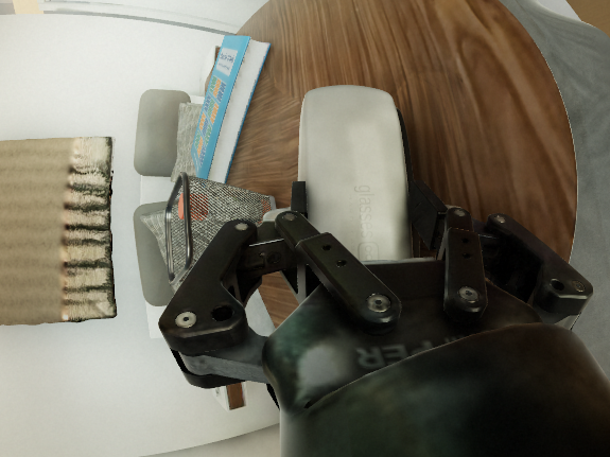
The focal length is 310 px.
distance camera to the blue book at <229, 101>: 41 centimetres
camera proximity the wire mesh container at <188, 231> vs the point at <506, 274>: the point at <506, 274>
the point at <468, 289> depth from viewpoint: 7 centimetres
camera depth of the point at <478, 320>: 7 centimetres
